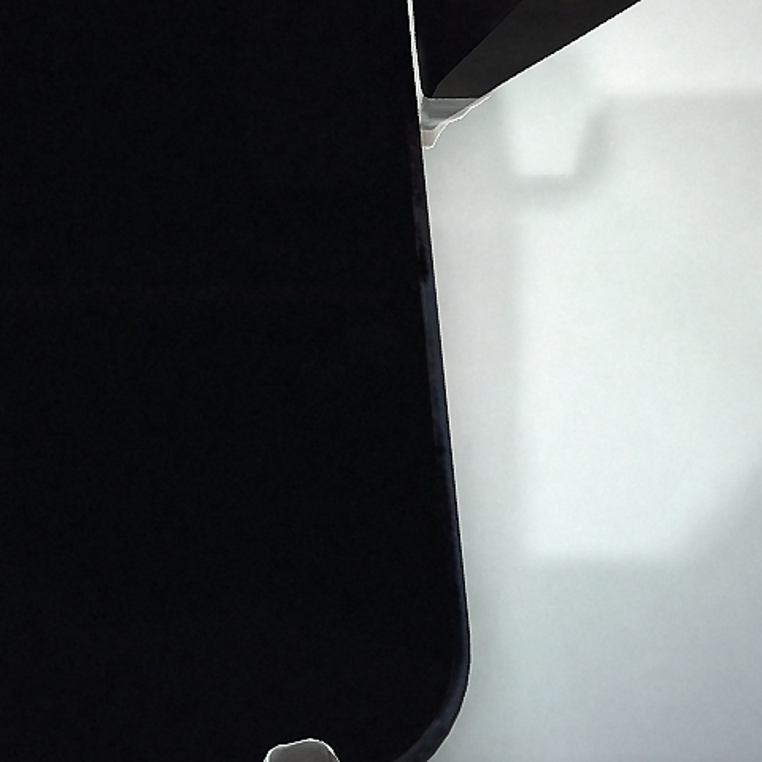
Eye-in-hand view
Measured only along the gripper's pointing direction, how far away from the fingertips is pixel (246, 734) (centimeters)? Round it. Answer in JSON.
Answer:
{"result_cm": 2}
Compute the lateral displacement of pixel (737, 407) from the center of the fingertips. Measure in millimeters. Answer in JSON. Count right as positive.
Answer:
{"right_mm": 77}
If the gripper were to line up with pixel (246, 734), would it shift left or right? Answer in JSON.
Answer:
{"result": "right"}
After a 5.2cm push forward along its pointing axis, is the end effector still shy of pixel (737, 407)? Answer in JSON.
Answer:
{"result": true}
